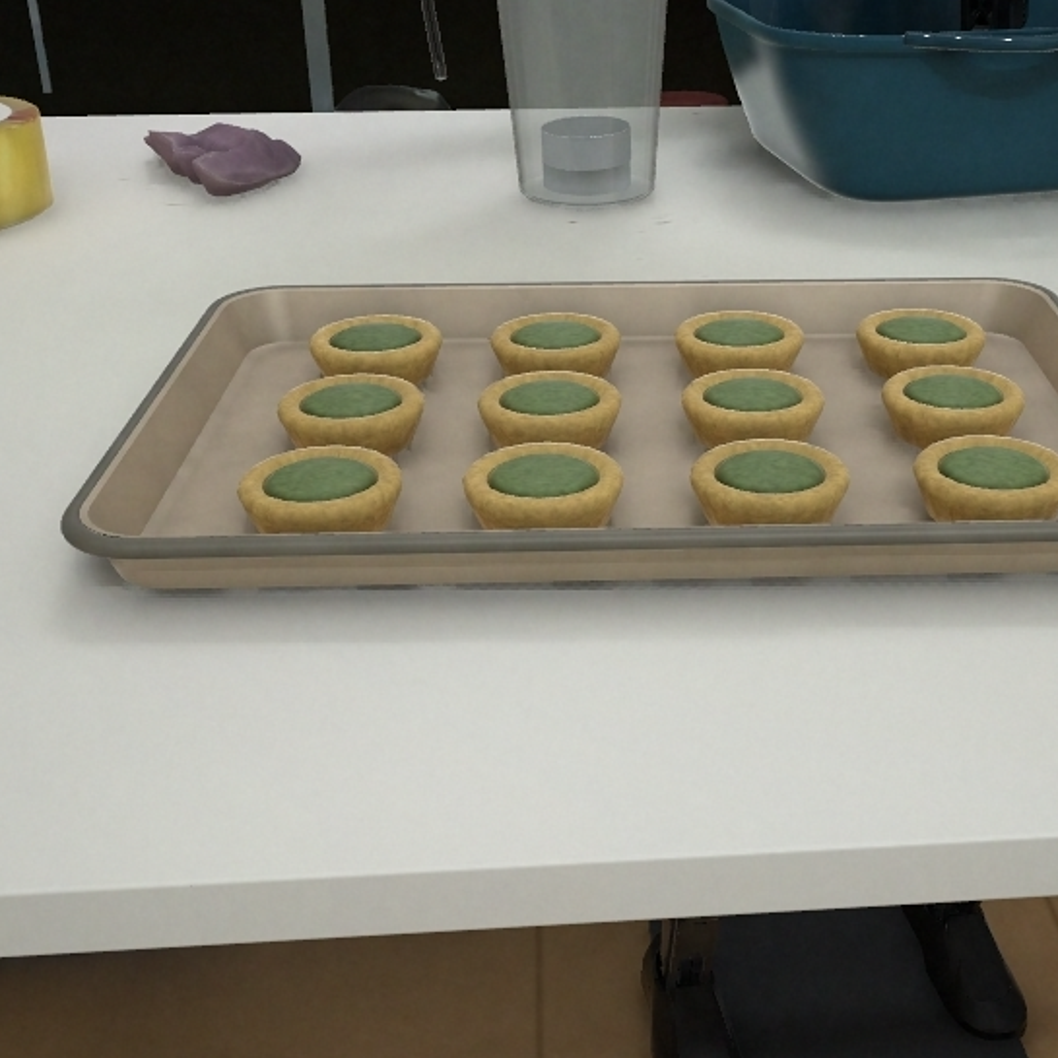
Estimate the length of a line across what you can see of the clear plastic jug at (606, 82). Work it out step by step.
Actual size ≈ 8.0 cm
Edges: (507, 82), (661, 82)
Size in pixels = 661 − 507 = 154 px
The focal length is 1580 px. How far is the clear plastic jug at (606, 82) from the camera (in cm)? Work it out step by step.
Depth = focal length × actual size / size in pixels = 1580 × 8.0 / 154 = 82.1 cm
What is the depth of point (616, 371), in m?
0.611
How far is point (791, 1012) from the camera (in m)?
1.406
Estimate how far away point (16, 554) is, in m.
0.478
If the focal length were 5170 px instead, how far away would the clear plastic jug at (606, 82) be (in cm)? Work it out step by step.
Depth = focal length × actual size / size in pixels = 5170 × 8.0 / 154 = 268.6 cm
